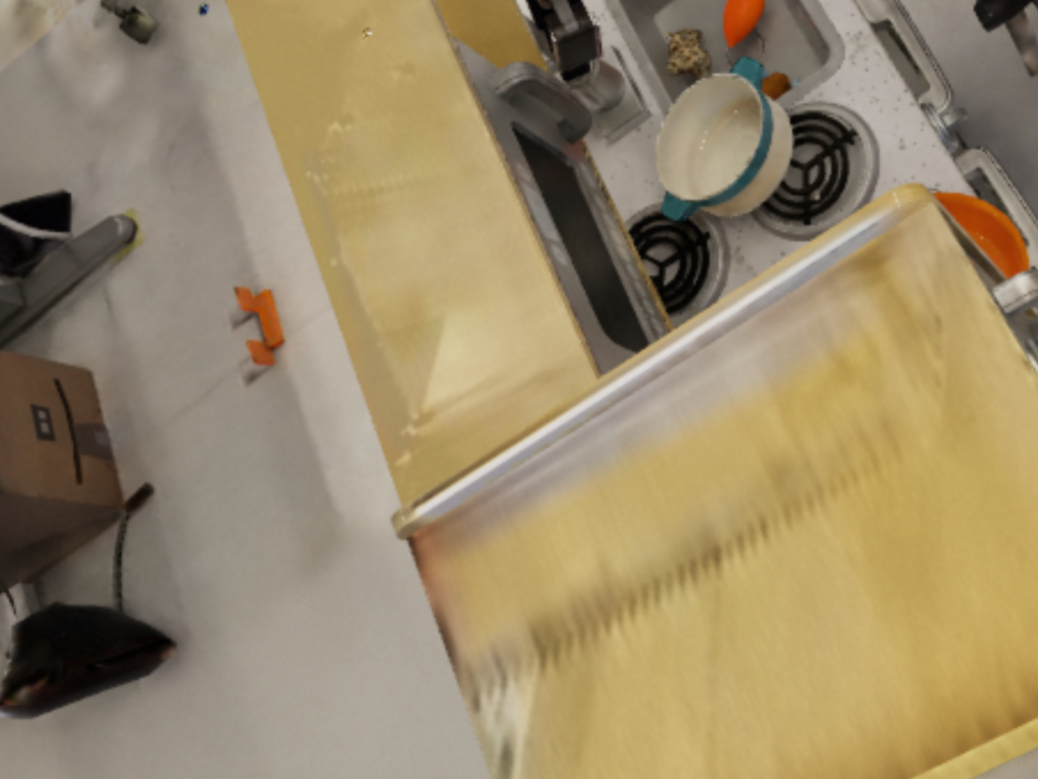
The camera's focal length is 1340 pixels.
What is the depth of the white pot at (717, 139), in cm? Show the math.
Real size ≈ 13.1 cm
Opposite edges: (657, 176), (785, 114)
Size in the image = √((785 - 657)² + (176 - 114)²) = 142 px
Distance from the camera = focal length × real size / size in the image = 1340 × 13.1 / 142 = 123.6 cm
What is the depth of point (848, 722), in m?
0.69
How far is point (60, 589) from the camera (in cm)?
246.3
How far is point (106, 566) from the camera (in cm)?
241.7
